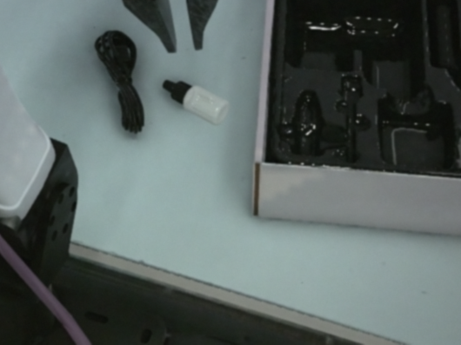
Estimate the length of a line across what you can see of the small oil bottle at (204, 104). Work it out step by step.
True size ~ 3.5 cm
Endpoints: (186, 94), (226, 116)
Apparent size = sqrt((226 - 186)**2 + (116 - 94)**2) = 46 px
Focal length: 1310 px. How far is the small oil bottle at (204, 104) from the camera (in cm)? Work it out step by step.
Distance = focal length * true size / apparent size = 1310 * 3.5 / 46 = 99.7 cm
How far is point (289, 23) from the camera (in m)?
1.00
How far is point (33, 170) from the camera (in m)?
0.73
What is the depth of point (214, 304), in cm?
90.2
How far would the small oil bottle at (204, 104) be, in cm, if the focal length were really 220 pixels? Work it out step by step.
Distance = focal length * true size / apparent size = 220 * 3.5 / 46 = 16.7 cm
